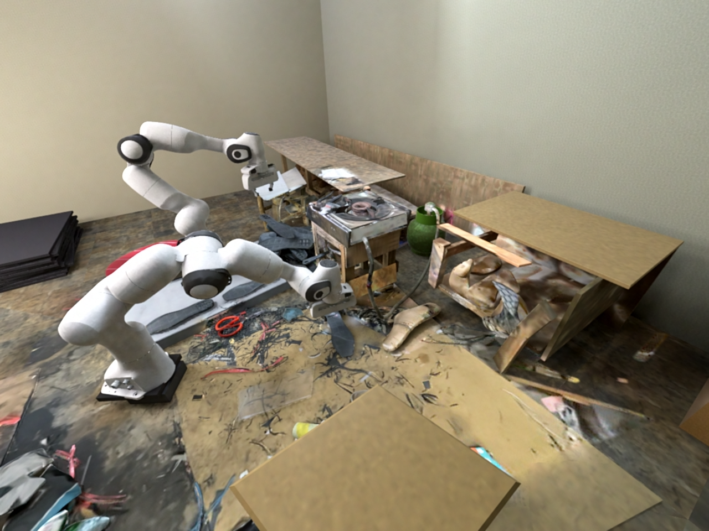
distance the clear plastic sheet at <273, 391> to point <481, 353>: 824 mm
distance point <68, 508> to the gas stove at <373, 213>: 1270 mm
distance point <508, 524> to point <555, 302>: 820 mm
